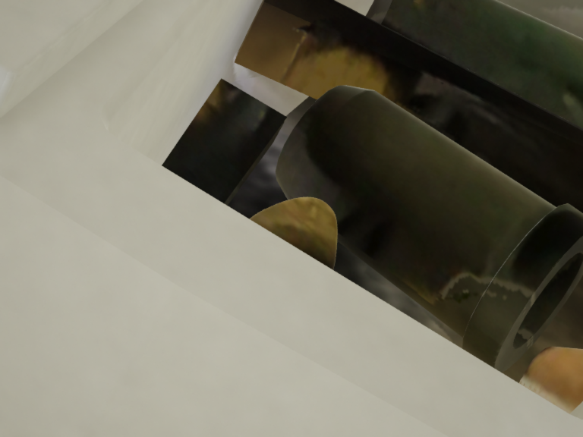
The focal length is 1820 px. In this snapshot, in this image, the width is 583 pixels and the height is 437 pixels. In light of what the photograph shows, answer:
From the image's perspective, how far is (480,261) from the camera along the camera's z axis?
21.31 inches

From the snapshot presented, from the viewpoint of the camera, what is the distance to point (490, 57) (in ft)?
2.191

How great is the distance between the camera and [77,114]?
46.6 centimetres

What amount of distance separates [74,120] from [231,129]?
12.7cm

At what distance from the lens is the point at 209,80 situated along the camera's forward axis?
0.609 m

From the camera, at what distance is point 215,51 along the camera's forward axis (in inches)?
23.26

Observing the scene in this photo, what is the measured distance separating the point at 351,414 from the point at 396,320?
32 millimetres

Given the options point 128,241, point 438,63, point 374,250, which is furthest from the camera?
point 438,63

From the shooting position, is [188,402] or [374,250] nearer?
[188,402]

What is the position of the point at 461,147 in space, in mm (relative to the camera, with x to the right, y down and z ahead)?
(53, -22, 569)

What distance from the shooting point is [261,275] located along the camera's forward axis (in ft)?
1.486

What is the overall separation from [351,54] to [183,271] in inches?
8.03

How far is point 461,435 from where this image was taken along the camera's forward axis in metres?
0.443

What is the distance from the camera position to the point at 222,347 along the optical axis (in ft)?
1.453

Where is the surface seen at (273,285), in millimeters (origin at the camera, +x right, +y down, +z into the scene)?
(-4, 17, 452)

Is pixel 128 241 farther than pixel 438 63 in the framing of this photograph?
No
